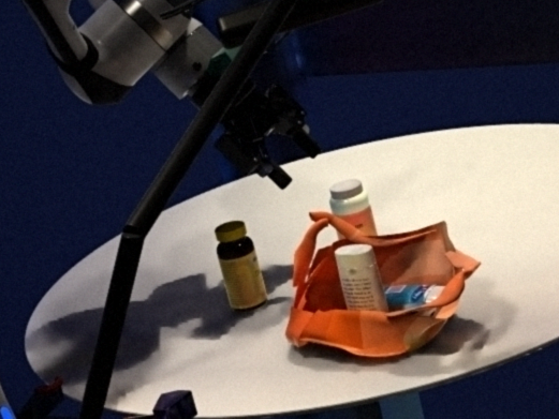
[request] How about the bottle located at (239, 264), does it exceed 2.4 cm across? (Y/N)
[reply] Y
[request] How long is the bottle located at (239, 264)?
[reply] 9 cm
[request] Find the real distance, not the image one, between the bottle located at (239, 264) and the orange bag located at (402, 262).
[reply] 21 cm
